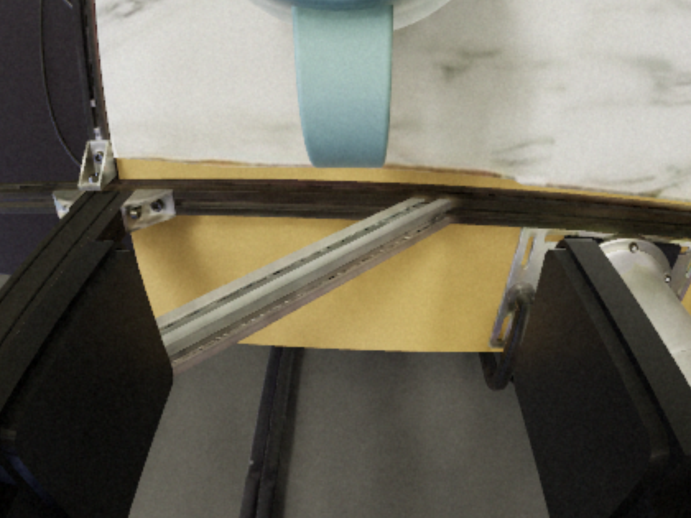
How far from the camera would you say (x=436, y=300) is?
0.378 meters

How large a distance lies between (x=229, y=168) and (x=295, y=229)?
2.55 inches

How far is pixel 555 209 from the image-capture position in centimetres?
30.4

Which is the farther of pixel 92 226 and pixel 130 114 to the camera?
pixel 130 114

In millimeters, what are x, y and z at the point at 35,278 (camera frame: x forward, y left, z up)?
(221, 167, -11)

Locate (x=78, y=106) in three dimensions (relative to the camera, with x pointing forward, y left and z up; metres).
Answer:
(0.487, 0.317, 0.179)

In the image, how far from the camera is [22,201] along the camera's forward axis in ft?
1.051

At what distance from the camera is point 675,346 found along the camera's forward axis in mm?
246

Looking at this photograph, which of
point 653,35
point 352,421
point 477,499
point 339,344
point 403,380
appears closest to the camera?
point 653,35

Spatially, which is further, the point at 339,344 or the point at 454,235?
the point at 339,344

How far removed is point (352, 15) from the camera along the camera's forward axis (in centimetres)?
11.3

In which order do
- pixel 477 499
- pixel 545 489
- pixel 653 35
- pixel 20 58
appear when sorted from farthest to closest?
pixel 477 499
pixel 20 58
pixel 653 35
pixel 545 489

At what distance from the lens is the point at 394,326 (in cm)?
39.5

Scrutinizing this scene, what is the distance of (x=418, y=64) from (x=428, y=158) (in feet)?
0.209

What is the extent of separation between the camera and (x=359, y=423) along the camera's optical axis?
2.484 feet

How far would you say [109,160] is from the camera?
306mm

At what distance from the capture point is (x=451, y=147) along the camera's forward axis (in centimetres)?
30.4

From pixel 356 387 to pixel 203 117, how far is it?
0.627m

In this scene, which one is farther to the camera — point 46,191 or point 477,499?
point 477,499

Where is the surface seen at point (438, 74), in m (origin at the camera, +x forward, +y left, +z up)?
(0.277, -0.057, 0.114)

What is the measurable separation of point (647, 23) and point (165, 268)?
0.399m

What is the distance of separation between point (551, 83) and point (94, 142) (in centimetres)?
31.4

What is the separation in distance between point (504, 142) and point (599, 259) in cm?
26.2
